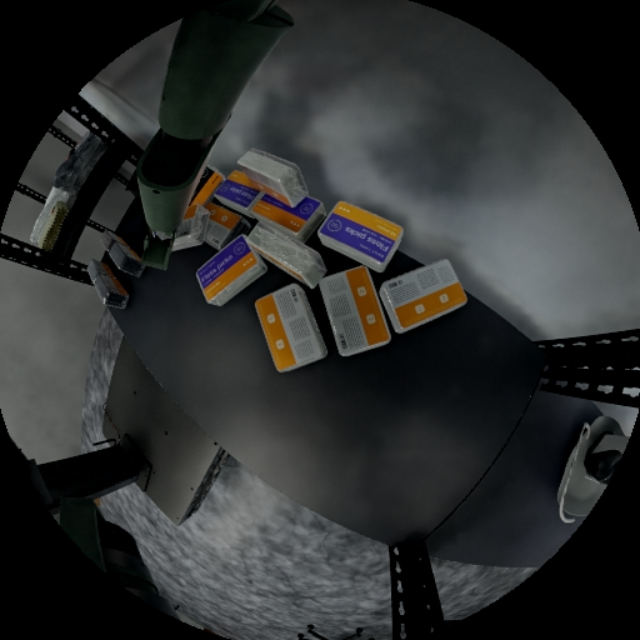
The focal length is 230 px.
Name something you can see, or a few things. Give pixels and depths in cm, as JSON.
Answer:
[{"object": "floss pick box", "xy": [420, 293], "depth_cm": 21.9}]

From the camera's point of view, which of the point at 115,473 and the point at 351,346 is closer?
the point at 351,346

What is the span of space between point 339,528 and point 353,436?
3.013 feet

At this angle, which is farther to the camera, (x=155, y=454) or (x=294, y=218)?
(x=155, y=454)

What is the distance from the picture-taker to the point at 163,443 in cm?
51.5

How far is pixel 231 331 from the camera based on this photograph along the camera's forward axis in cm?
28.6

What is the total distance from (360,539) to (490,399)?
1.01 meters

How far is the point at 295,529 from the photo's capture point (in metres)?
0.74

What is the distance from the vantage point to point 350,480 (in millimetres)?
233

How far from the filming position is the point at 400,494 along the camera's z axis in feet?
0.71

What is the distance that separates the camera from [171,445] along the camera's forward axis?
50.7 centimetres

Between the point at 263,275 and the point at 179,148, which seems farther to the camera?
the point at 263,275

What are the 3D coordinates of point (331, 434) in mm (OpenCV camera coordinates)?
(14, 134, 246)

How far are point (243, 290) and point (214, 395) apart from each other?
0.15 metres

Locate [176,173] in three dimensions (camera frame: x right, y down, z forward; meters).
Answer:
(-0.091, -0.093, 0.104)

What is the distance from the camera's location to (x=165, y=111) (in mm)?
64

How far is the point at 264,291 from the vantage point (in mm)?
284

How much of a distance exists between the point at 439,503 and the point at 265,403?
0.893ft
